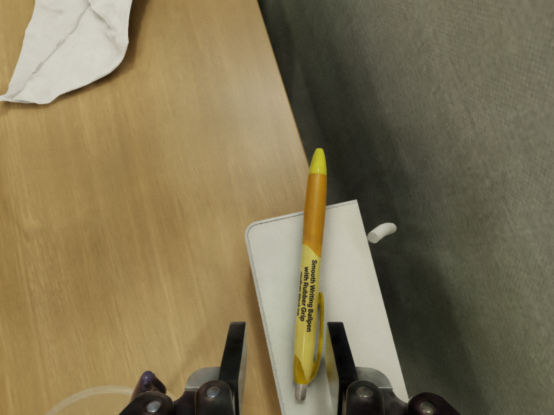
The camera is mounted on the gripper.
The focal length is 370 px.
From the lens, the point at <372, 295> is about 21.3 cm away.
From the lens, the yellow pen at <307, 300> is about 20.1 cm away.
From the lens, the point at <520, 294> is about 23.3 cm away.
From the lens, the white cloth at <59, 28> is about 32.4 cm away.
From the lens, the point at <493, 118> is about 21.6 cm away.
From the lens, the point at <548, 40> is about 17.0 cm away.
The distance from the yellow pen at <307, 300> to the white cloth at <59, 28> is 31.5 cm.
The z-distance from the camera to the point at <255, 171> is 30.9 cm.
